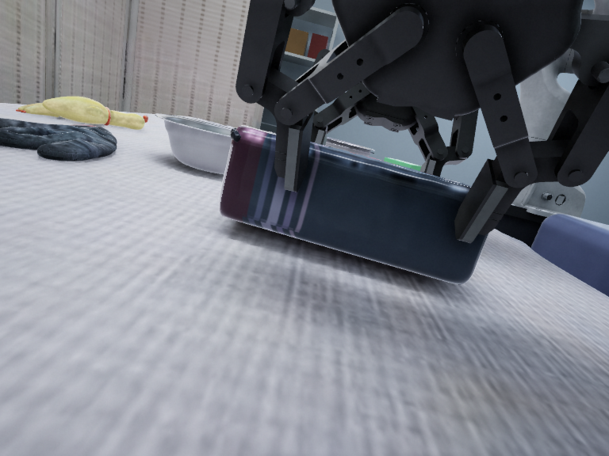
Operator: Could you estimate how far the yellow rubber chicken located at column 91, row 111 is from the camera? Report lengths in m.
Robot: 0.502 meters.
Operator: how far away is pixel column 254, row 41 from the camera in this shot
Report lengths in m.
Robot: 0.143 meters.
Operator: is the dark grey striped glove located at column 53, row 147 more distant from the lens than the steel bowl located at column 201, row 136
Answer yes or no.
Robot: No.
Operator: Which of these two is further from the camera: pixel column 485, row 275, pixel column 441, row 281?
Robot: Pixel column 485, row 275.
Operator: Report the point-to-point distance between the steel bowl located at column 201, row 136 and the dark grey striped glove located at column 53, row 147. Report lengths in m.
Robot: 0.123 meters.
Operator: Am I right that pixel column 238, row 14 is closer to the camera than pixel column 559, row 381, or not? Answer yes or no.
Robot: No.
Operator: Pixel column 520, row 39 vs pixel column 465, row 137: is the first one nearer the camera? Answer yes or no.
Robot: Yes.
